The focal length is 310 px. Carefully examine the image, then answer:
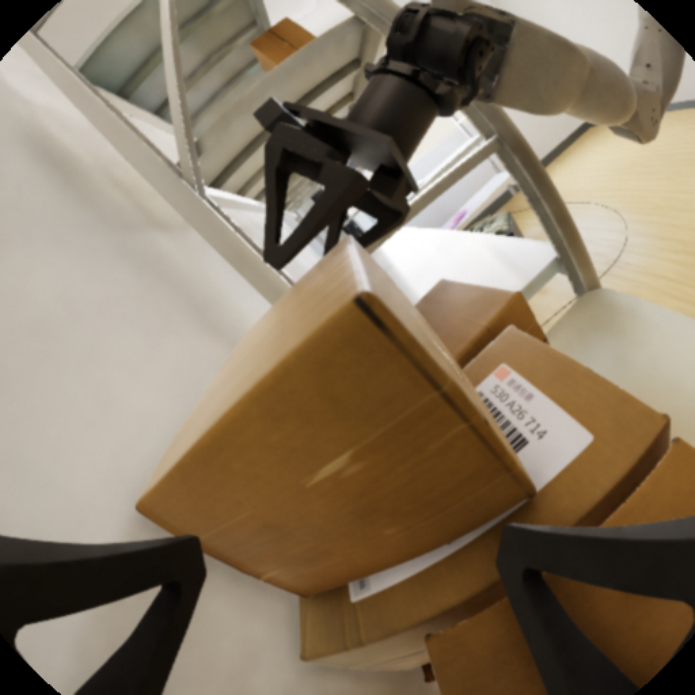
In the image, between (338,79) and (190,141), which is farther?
(338,79)

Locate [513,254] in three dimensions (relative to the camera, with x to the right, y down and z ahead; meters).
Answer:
(0.314, -0.175, 0.510)

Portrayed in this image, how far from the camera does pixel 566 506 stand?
0.268ft

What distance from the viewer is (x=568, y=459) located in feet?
0.309

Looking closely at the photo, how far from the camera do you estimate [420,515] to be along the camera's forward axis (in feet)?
0.309

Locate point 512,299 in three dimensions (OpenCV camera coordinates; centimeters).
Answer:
(11.6, -3.4, 19.5)

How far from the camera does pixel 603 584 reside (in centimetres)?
2.8

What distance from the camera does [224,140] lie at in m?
0.379

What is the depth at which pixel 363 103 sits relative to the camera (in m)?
0.163

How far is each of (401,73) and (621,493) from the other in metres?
0.255

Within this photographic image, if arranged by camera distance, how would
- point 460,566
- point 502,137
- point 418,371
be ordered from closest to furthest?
point 418,371 → point 460,566 → point 502,137

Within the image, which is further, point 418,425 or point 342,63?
point 342,63

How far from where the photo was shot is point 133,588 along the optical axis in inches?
1.42

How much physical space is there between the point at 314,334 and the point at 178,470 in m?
0.067

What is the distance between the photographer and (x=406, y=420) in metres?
0.076

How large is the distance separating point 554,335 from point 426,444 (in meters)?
0.417

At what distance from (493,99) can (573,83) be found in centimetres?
10.1

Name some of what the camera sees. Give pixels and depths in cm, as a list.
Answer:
- brown cardboard parcel (352, 493): 8.8 cm
